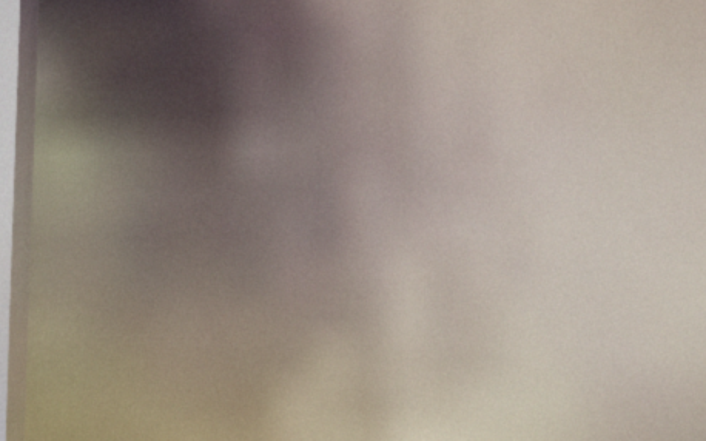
**What's the distance to the surface at (629, 350) from the camera position?
A) 10 inches
B) 18 inches
C) 6 inches
D) 3 inches**
D

**Length of the straight line joining the surface at (378, 23) and the surface at (571, 429)?
A) 2 inches
B) 1 inch**
B

**Is the surface at (276, 384) less than 6 inches from the camera?
A) Yes
B) No**
A

**From where this photo was taken, how far away is the surface at (275, 77)?
A) 7 inches
B) 3 inches**
B

